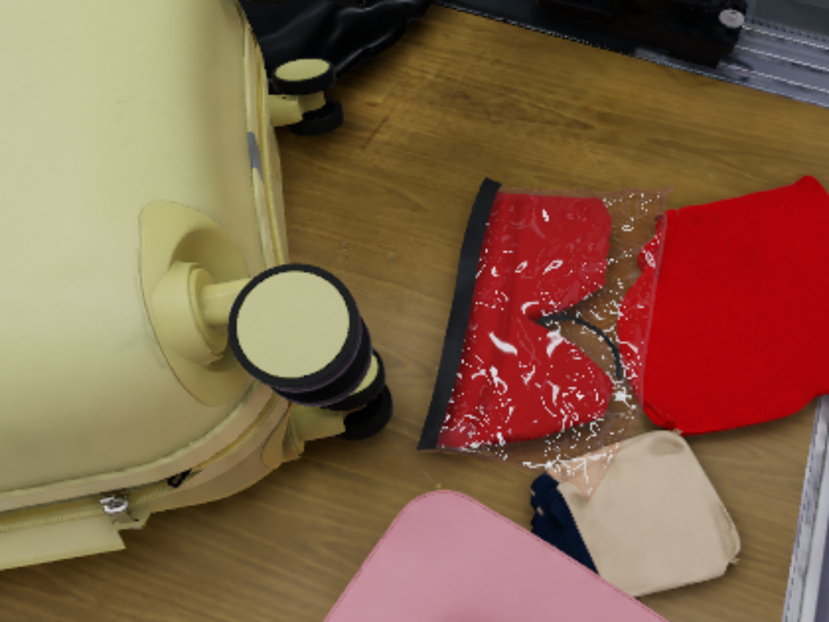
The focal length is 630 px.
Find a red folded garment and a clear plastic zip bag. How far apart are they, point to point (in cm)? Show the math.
Red folded garment: at (784, 314), depth ≈ 51.0 cm
Clear plastic zip bag: at (581, 257), depth ≈ 49.8 cm
Offset across the image ≈ 17.1 cm
Depth offset = 51.0 − 49.8 = 1.2 cm
Total distance = √(offset across the image² + depth offset²) = √(17.1² + 1.2²) = 17.1 cm
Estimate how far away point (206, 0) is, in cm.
37.8
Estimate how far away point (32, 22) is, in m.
0.315
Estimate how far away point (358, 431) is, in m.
0.449
